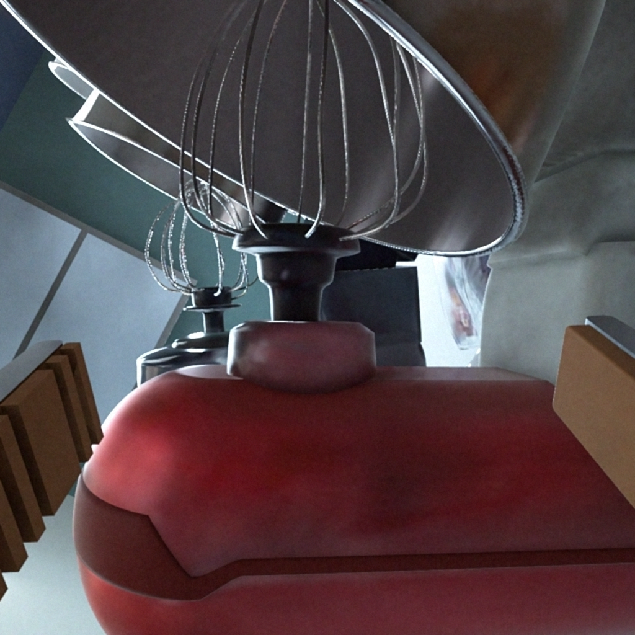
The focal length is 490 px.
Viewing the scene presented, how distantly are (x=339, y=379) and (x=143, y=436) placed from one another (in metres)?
0.070

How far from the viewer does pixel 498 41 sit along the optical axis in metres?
0.117

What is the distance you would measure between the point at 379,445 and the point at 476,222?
0.123 meters

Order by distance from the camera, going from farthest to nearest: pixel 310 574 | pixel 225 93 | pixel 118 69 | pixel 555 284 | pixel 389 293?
1. pixel 389 293
2. pixel 225 93
3. pixel 118 69
4. pixel 555 284
5. pixel 310 574

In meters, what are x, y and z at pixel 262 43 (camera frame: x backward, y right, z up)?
(-0.299, -0.033, 0.167)

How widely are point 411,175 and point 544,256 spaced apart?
0.217 feet

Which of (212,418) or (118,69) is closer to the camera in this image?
(212,418)

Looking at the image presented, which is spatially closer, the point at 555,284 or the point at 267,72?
the point at 555,284

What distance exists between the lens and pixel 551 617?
16.0cm

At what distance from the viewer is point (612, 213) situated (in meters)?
0.182

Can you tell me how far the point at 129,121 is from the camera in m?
0.381

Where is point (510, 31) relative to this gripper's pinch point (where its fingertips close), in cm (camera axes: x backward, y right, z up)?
(-4.6, 4.5, 7.8)

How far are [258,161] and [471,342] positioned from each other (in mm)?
444

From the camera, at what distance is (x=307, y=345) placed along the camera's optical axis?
0.581 ft

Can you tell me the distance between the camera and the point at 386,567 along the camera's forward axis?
150mm

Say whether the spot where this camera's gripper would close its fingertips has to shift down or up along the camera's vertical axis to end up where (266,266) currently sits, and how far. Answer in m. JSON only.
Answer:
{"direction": "up", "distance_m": 0.030}

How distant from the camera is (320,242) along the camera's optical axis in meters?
0.188

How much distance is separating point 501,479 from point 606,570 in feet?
0.148

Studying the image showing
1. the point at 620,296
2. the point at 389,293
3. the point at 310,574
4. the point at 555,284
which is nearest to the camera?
the point at 310,574

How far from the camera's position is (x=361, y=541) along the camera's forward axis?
15.1 centimetres

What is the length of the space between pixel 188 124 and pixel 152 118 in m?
0.021

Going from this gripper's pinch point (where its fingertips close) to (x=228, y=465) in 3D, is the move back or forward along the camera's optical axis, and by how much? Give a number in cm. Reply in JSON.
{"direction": "forward", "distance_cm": 8.0}

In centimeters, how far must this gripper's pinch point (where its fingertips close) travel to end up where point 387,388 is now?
11.5

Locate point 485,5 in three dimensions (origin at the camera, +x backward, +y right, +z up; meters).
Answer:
(-0.113, 0.039, 0.072)

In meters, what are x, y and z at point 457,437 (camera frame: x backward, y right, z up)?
(-0.167, 0.048, -0.041)

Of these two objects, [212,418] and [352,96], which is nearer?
[212,418]

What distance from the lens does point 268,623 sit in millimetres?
148
